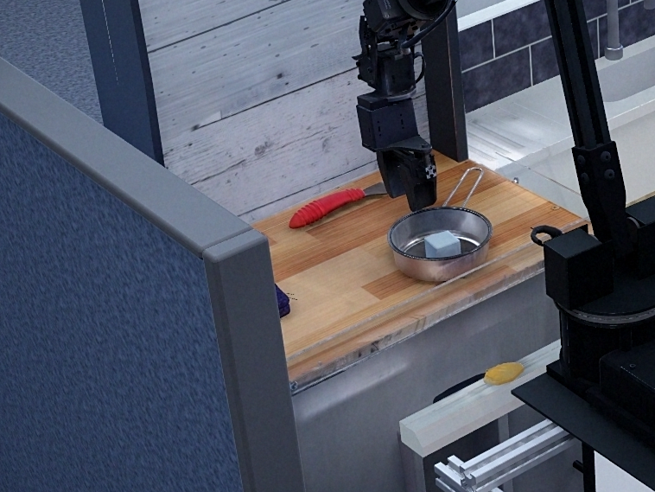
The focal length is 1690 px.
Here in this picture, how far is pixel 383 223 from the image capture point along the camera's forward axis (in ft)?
5.276

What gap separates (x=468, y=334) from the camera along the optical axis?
1.530 metres

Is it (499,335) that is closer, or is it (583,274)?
(583,274)

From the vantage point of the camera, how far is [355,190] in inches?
64.62

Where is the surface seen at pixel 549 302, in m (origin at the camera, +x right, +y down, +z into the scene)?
(0.206, 0.052, 1.575)

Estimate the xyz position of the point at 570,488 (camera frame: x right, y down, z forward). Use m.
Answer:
(0.244, 0.244, 1.696)

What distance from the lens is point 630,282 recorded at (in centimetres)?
129.5

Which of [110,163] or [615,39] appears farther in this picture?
[615,39]

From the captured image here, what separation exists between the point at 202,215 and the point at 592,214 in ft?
1.012

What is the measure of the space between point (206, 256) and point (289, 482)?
0.203 m

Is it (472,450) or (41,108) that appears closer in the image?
(41,108)

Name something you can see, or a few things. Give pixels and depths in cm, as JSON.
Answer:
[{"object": "fork", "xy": [314, 209], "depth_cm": 161.8}, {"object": "silver metal saucepan", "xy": [460, 220], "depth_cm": 156.2}]

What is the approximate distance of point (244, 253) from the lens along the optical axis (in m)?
1.127

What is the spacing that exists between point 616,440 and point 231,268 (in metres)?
0.346

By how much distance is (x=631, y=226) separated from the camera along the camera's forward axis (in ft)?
4.226

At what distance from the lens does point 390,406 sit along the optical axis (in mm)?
1507

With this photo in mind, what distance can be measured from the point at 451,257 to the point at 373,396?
0.461 ft

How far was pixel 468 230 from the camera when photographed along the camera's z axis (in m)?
1.561
